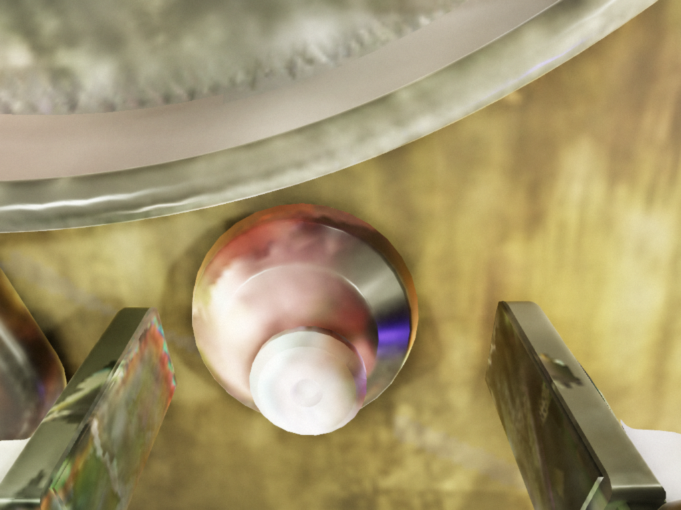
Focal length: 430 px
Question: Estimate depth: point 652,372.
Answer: 105 millimeters

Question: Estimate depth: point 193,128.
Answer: 61 millimeters

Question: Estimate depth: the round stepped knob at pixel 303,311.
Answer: 79 millimeters

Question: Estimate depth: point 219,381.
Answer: 89 millimeters

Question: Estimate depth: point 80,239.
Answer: 102 millimeters

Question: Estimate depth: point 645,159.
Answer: 92 millimeters

